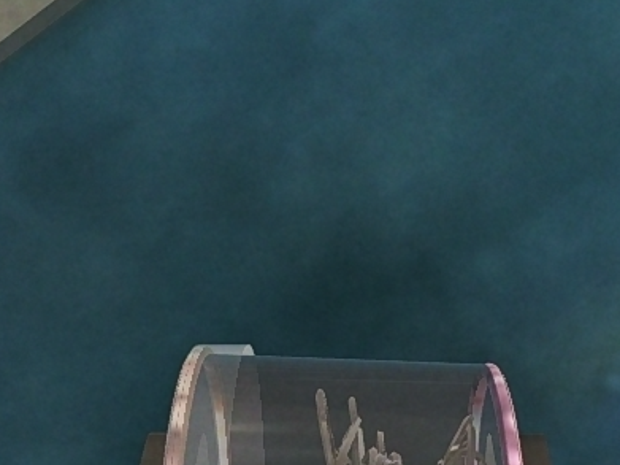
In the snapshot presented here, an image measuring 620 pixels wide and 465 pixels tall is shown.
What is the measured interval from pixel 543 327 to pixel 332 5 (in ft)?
0.18

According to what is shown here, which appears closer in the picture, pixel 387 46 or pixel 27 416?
pixel 387 46

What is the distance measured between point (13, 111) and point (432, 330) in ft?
0.21

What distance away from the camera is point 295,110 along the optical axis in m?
0.15

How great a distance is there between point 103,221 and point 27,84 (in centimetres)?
2.0

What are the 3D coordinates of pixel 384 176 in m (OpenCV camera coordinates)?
(0.010, -0.007, 0.158)

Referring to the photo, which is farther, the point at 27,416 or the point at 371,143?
the point at 27,416

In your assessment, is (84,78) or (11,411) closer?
(84,78)

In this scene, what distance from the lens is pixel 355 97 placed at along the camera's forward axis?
15.2 centimetres

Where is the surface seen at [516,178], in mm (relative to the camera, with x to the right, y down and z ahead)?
(27, -7, 157)

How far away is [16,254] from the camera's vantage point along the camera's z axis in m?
0.17

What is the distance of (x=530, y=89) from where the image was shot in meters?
0.15

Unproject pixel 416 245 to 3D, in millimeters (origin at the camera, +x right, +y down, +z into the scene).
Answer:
(14, 2, 163)

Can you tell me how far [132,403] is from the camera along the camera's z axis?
17.7 cm

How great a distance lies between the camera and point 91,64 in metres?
0.15

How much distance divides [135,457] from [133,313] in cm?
2.6

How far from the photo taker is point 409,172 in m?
0.16

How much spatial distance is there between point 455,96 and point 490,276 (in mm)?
27

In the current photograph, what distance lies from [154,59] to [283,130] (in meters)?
0.02

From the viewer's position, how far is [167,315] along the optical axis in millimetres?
170

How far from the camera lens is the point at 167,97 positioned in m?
0.15
